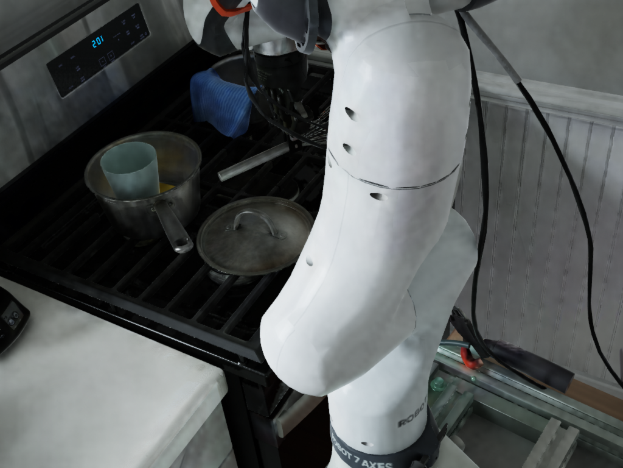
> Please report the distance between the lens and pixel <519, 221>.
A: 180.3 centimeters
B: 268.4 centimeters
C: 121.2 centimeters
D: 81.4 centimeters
A
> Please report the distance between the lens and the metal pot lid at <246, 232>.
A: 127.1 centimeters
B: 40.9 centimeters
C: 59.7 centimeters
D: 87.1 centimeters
A
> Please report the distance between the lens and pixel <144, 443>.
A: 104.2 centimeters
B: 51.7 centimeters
A
